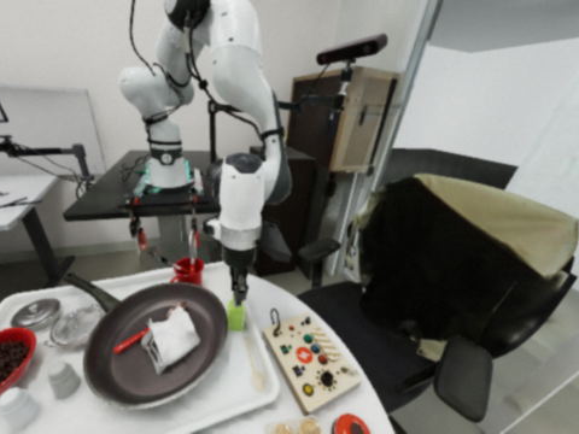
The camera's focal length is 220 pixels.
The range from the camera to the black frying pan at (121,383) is 412 mm.
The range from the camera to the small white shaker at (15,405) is 303 mm.
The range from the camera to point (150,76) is 617 mm.
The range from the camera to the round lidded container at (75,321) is 455 mm.
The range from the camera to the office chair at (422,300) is 978 mm.
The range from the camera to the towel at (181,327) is 492 mm.
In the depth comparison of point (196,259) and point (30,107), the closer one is point (196,259).
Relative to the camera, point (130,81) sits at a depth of 581 mm.
